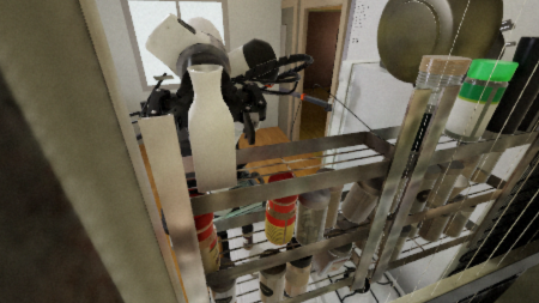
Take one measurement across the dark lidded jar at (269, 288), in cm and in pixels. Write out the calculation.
Real size ≈ 4.1 cm
Opposite edges: (258, 288), (283, 288)
Size in pixels = 283 - 258 = 25 px
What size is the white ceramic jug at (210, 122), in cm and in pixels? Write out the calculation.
Real size ≈ 13.8 cm
Opposite edges: (208, 64), (214, 190)
Size in pixels = √((214 - 208)² + (190 - 64)²) = 126 px
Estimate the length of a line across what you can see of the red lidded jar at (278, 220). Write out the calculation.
Real size ≈ 4.0 cm
Opposite edges: (266, 220), (294, 222)
Size in pixels = √((294 - 266)² + (222 - 220)²) = 28 px
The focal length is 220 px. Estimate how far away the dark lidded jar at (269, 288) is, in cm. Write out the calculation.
Depth = focal length × real size / size in pixels = 220 × 4.1 / 25 = 36.1 cm
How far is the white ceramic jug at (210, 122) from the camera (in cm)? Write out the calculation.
Depth = focal length × real size / size in pixels = 220 × 13.8 / 126 = 24.1 cm
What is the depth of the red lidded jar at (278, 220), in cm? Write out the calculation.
Depth = focal length × real size / size in pixels = 220 × 4.0 / 28 = 31.4 cm
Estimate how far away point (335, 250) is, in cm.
35.4
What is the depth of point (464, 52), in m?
0.439
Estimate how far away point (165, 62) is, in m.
0.342
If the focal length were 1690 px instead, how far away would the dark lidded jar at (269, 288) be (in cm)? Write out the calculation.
Depth = focal length × real size / size in pixels = 1690 × 4.1 / 25 = 277.2 cm
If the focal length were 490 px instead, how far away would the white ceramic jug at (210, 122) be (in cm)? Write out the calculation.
Depth = focal length × real size / size in pixels = 490 × 13.8 / 126 = 53.7 cm
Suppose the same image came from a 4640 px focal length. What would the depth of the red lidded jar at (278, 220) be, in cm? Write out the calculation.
Depth = focal length × real size / size in pixels = 4640 × 4.0 / 28 = 662.9 cm
